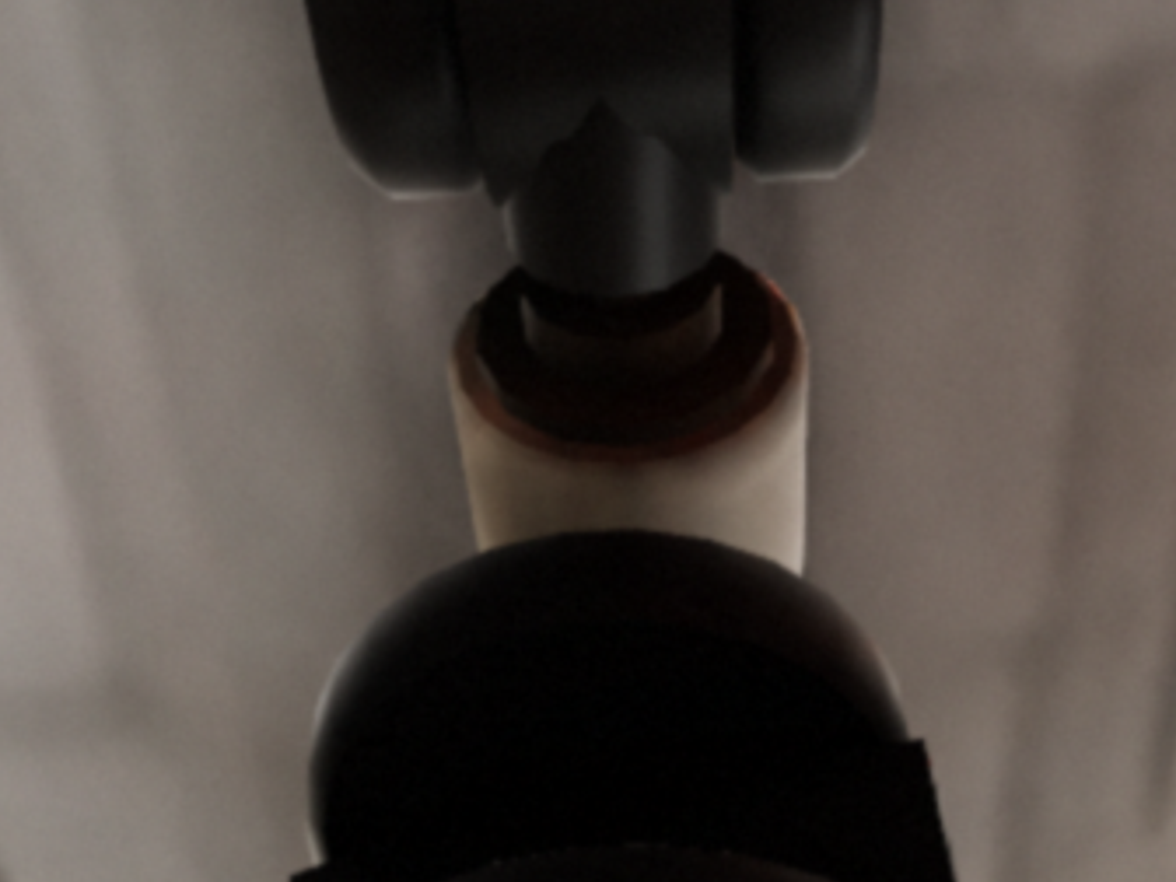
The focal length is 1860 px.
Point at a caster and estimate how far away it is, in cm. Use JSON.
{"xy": [600, 5], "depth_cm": 8.2}
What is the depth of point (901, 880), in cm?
7.8
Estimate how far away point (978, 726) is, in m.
0.15
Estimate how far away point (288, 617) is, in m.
0.14
